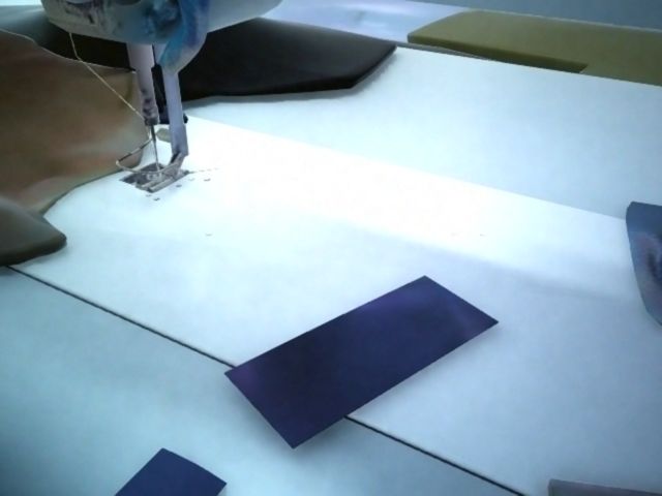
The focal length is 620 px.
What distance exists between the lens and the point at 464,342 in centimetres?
22.0

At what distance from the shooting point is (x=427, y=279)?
25.2 cm

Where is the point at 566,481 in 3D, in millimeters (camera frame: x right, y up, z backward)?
(64, -64, -168)

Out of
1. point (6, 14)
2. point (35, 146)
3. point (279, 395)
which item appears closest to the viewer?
point (279, 395)

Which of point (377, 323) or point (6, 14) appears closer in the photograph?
point (377, 323)

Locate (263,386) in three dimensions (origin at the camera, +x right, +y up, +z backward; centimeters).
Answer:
(-2.2, -4.5, -20.0)

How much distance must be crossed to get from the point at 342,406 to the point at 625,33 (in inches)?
28.06

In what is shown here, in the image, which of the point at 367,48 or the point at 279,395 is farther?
the point at 367,48

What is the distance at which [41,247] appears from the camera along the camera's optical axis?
0.265m

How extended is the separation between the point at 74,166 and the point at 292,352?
0.192m

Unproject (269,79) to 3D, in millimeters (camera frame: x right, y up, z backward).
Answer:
(-45, 124, -453)

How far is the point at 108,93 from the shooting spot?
1.159 ft

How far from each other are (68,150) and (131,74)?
2.35 inches

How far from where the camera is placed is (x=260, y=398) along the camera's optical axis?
196 mm

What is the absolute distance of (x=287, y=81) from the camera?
45.0 cm

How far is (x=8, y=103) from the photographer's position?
33.4cm

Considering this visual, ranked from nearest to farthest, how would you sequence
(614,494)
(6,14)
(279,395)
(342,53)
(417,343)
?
(614,494) → (279,395) → (417,343) → (6,14) → (342,53)

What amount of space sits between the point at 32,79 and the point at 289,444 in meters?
0.270

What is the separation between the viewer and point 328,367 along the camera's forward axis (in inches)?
8.19

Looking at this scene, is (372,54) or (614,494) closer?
(614,494)

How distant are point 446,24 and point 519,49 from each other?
140 mm

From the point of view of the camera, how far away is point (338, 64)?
1.562ft
